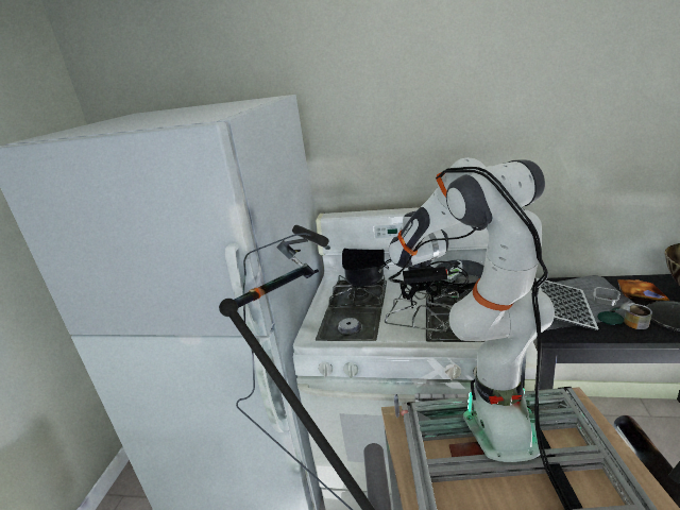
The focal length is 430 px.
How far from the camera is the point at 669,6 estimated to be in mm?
1523

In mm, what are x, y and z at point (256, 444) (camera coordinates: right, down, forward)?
(-316, 718, 1612)

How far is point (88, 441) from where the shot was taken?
2036mm

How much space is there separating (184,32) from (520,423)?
1960mm

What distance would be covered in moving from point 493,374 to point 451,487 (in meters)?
0.303

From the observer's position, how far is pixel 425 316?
1.587m

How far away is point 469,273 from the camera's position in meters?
1.751

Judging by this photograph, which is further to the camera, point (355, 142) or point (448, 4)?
point (355, 142)

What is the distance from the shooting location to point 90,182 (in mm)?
1234

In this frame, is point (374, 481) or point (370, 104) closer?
point (374, 481)

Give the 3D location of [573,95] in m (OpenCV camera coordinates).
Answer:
(0.929, -0.637, 1.697)

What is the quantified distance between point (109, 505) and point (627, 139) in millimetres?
2853

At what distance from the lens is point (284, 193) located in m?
1.569

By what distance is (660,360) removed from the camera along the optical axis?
158.6 cm

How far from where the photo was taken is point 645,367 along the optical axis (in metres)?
2.166

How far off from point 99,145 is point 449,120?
4.371 feet

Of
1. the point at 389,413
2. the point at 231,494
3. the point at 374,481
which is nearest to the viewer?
the point at 374,481

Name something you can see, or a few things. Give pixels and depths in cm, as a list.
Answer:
- freezer door [153, 224]: 126.0 cm
- drip pan [372, 318]: 164.9 cm
- clear container [613, 293]: 181.9 cm
- black quilted square [349, 260]: 176.3 cm
